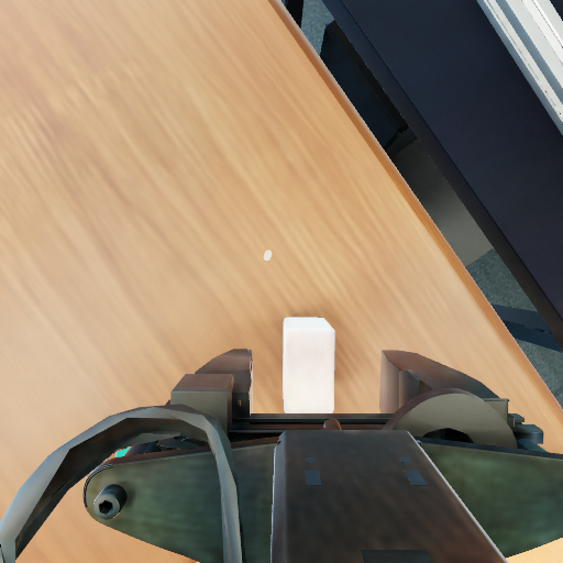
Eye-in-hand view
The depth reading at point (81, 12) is 185 millimeters.
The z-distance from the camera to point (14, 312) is 191 millimeters.
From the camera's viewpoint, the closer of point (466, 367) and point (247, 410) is point (247, 410).
